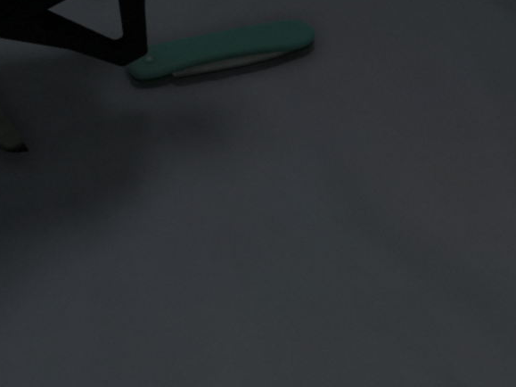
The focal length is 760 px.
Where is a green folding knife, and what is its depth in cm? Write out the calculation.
Pixel: (176, 61)
Endpoints: (127, 69), (314, 32)
Apparent size = √((314 − 127)² + (69 − 32)²) = 191 px
Actual size ≈ 10.0 cm
Depth = focal length × actual size / apparent size = 760 × 10.0 / 191 = 39.8 cm
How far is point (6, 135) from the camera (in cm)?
35.0
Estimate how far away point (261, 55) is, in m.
0.394
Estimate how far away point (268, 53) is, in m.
0.395
